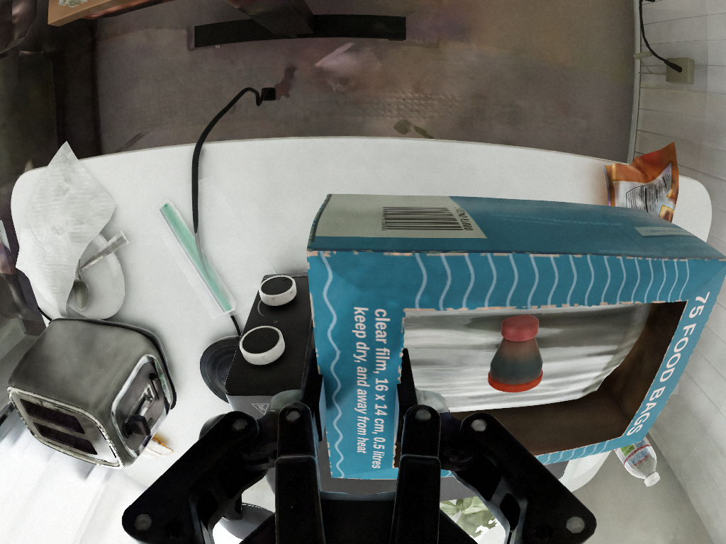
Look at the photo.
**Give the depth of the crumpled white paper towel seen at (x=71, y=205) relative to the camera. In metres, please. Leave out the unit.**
0.414

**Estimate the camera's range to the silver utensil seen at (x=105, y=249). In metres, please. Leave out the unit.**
0.436

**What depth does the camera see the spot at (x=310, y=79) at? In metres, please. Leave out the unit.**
1.025

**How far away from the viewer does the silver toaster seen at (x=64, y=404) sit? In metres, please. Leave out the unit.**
0.354

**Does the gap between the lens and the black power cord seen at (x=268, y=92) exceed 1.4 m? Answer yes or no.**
No

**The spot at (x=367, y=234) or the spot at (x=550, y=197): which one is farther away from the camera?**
spot at (x=550, y=197)

